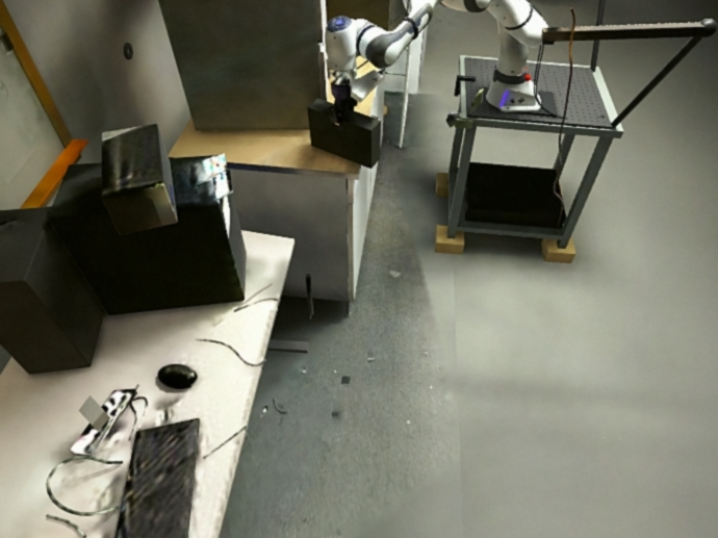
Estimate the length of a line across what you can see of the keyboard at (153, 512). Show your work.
Physical span ≈ 16.1 cm
Opposite edges: (120, 509), (190, 517)
Apparent span = √((190 - 120)² + (517 - 509)²) = 70 px
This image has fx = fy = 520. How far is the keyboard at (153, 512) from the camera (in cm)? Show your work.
Distance from the camera = focal length × physical span / apparent span = 520 × 16.1 / 70 = 119.6 cm
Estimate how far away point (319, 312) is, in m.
2.38
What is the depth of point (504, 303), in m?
2.48
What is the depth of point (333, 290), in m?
2.26
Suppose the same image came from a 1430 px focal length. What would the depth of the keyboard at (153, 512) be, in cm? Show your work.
Distance from the camera = focal length × physical span / apparent span = 1430 × 16.1 / 70 = 328.9 cm
